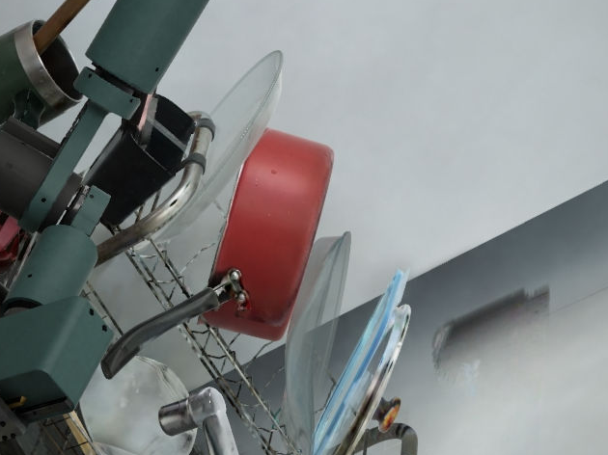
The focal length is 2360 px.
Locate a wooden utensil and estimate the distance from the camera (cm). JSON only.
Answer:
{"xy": [49, 35], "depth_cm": 208.7}

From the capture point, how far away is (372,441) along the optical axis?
235.3cm

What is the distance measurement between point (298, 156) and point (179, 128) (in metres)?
0.150

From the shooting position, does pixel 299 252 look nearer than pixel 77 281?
No

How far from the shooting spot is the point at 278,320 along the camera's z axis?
2.099m

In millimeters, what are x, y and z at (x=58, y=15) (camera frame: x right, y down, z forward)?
(-217, -187, 2080)

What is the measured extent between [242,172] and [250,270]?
8.7 cm

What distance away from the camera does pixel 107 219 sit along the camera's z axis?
2.128 meters

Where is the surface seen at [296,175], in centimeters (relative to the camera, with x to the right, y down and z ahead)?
(-0.6, -4.6, 208.5)

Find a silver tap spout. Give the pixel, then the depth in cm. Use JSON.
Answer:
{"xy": [211, 412], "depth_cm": 174.5}

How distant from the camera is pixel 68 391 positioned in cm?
161.0

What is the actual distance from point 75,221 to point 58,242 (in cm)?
3.0

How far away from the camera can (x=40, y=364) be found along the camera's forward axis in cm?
160.2

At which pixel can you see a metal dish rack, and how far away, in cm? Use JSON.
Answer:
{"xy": [185, 196], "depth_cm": 204.6}

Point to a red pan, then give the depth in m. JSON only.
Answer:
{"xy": [249, 273], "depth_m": 2.072}

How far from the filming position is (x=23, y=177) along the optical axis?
176.1 centimetres

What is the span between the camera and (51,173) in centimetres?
176.5

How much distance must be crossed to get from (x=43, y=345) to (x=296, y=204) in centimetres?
49.5

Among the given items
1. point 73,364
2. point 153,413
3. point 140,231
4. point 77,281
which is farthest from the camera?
point 153,413

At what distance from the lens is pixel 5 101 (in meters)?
2.105

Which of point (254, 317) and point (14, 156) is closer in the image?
point (14, 156)
